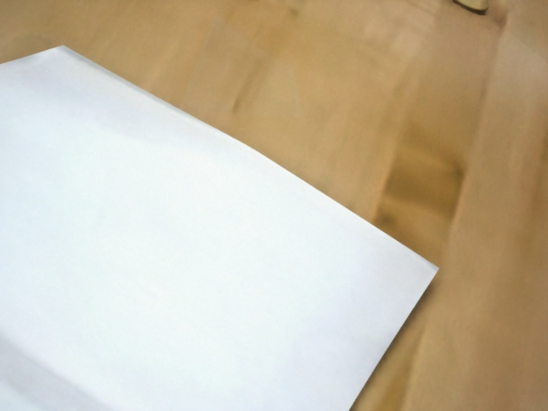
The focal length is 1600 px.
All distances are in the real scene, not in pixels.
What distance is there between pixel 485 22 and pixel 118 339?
0.908 feet

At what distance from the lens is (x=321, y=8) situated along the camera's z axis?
2.007ft

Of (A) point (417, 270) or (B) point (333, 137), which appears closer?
(A) point (417, 270)

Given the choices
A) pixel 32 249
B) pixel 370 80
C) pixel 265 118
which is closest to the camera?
pixel 32 249

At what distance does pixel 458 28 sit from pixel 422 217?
0.429 ft

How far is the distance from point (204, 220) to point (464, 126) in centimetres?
14.3

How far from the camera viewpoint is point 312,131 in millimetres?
549

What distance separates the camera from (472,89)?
61.1 centimetres

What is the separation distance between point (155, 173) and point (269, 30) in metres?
0.115

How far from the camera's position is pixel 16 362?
41.4 centimetres

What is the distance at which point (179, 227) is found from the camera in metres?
0.478

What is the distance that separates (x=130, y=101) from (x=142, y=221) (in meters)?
0.056

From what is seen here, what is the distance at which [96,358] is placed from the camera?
16.81 inches

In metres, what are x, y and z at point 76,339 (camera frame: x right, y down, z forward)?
(-0.053, 0.036, 0.430)

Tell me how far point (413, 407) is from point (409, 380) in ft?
0.034

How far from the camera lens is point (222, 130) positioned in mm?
530

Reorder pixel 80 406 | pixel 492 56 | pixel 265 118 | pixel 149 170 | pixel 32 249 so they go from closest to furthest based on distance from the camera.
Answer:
pixel 80 406
pixel 32 249
pixel 149 170
pixel 265 118
pixel 492 56

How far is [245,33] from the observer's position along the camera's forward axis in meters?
0.578

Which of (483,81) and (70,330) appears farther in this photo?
(483,81)

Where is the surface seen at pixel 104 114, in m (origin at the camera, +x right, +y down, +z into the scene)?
(-0.054, -0.029, 0.504)

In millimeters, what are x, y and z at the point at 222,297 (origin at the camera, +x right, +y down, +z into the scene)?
(-15, 27, 464)

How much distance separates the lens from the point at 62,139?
1.597 feet

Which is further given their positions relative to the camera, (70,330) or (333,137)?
(333,137)
